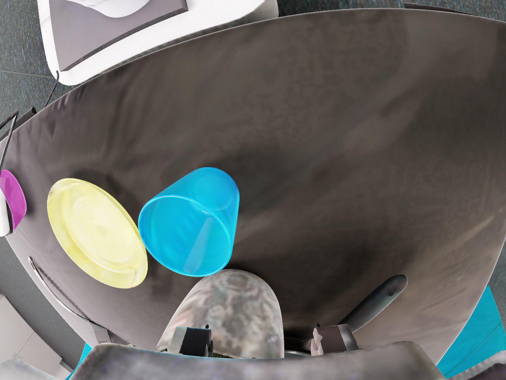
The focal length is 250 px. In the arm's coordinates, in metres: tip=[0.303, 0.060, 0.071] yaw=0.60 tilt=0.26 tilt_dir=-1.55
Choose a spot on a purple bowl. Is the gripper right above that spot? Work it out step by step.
Purple bowl: at (16, 194)
Going straight down, the gripper lands at: (281, 184)
Offset right in the image ≈ -0.424 m
Offset up in the image ≈ -0.035 m
Image right, in the arm's axes = (cos(yaw), sin(yaw)) = (cos(0.60), sin(0.60)) = (0.825, 0.565)
Image up, in the arm's axes = (-sin(yaw), cos(yaw)) = (-0.565, 0.825)
Move = offset right * image right + offset up * image up = -0.424 * (0.825, 0.565) + (-0.035) * (-0.565, 0.825) = (-0.330, -0.268) m
New position = tip + move = (0.303, 0.060) + (-0.330, -0.268) = (-0.027, -0.208) m
Length of the move = sqrt((-0.330)^2 + (-0.268)^2) = 0.425 m
Lined up (within 0.02 m)? 0.425 >= 0.02, so no
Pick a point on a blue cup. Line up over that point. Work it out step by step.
Blue cup: at (191, 242)
Going straight down, the gripper lands at: (281, 184)
Offset right in the image ≈ -0.078 m
Offset up in the image ≈ -0.041 m
Image right, in the arm's axes = (cos(yaw), sin(yaw)) = (cos(0.60), sin(0.60)) = (0.825, 0.565)
Image up, in the arm's axes = (-sin(yaw), cos(yaw)) = (-0.565, 0.825)
Move = offset right * image right + offset up * image up = -0.078 * (0.825, 0.565) + (-0.041) * (-0.565, 0.825) = (-0.041, -0.078) m
New position = tip + move = (0.303, 0.060) + (-0.041, -0.078) = (0.262, -0.018) m
Length of the move = sqrt((-0.041)^2 + (-0.078)^2) = 0.088 m
Already lined up (within 0.02 m)? 0.088 >= 0.02, so no
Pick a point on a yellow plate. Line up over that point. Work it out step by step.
Yellow plate: at (93, 248)
Going straight down, the gripper lands at: (281, 184)
Offset right in the image ≈ -0.275 m
Offset up in the image ≈ -0.124 m
Image right, in the arm's axes = (cos(yaw), sin(yaw)) = (cos(0.60), sin(0.60)) = (0.825, 0.565)
Image up, in the arm's axes = (-sin(yaw), cos(yaw)) = (-0.565, 0.825)
Move = offset right * image right + offset up * image up = -0.275 * (0.825, 0.565) + (-0.124) * (-0.565, 0.825) = (-0.157, -0.258) m
New position = tip + move = (0.303, 0.060) + (-0.157, -0.258) = (0.146, -0.198) m
Length of the move = sqrt((-0.157)^2 + (-0.258)^2) = 0.302 m
Already lined up (within 0.02 m)? 0.302 >= 0.02, so no
